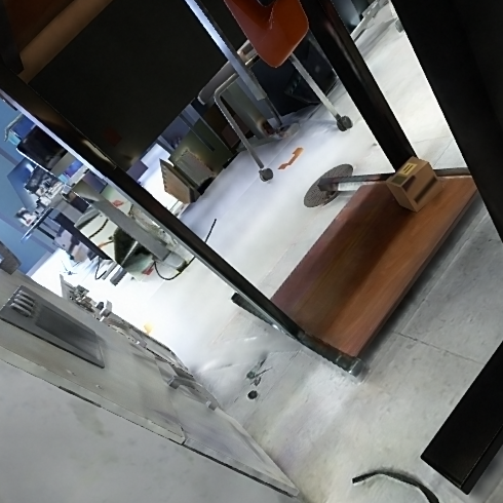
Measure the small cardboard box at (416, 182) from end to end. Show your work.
Actual size ≈ 10.3 cm
Edges: (397, 200), (432, 168)
Apparent size = sqrt((432 - 397)^2 + (200 - 168)^2) = 47 px
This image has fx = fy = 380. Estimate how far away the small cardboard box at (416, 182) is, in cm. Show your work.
Distance = focal length * actual size / apparent size = 380 * 10.3 / 47 = 83.3 cm
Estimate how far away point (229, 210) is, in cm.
192.2
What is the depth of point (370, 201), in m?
1.02
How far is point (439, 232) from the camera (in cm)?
76.9
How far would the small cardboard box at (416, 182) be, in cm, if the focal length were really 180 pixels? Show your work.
Distance = focal length * actual size / apparent size = 180 * 10.3 / 47 = 39.4 cm
